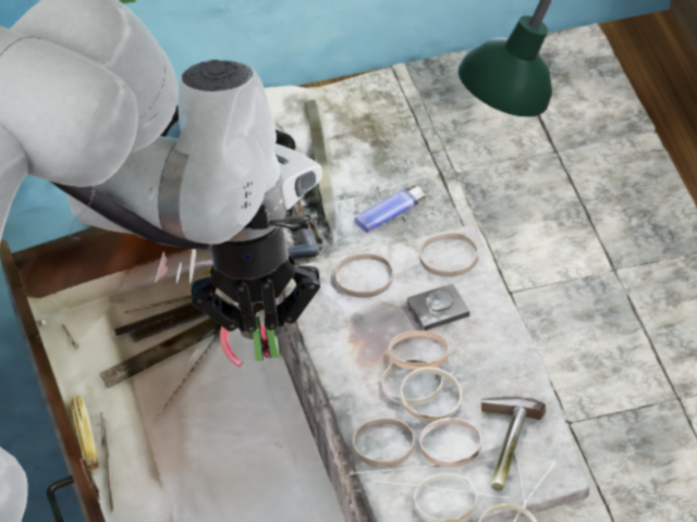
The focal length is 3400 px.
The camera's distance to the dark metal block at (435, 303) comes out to 11.4 ft.
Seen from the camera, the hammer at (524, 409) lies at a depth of 11.0 ft.
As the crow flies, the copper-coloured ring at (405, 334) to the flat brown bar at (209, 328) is 1.3 ft.
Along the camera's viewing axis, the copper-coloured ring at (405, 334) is 11.3 ft out.
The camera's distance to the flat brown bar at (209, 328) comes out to 12.4 ft.
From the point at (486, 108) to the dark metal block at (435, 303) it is 1.2 ft.
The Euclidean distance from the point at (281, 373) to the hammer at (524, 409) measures 1.4 ft.
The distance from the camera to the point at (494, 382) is 11.2 ft.
